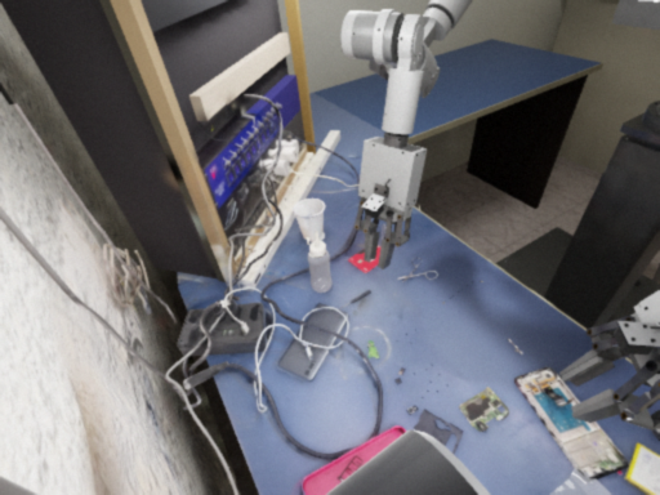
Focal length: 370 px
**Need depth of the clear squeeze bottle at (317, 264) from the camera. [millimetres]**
The clear squeeze bottle at (317, 264) lies at roughly 702 millimeters from the camera.

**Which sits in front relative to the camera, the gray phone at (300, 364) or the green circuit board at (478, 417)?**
For the gray phone at (300, 364) versus the green circuit board at (478, 417), closer to the camera is the green circuit board.

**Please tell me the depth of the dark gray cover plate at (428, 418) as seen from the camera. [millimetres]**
The z-distance from the camera to the dark gray cover plate at (428, 418) is 560 millimeters.

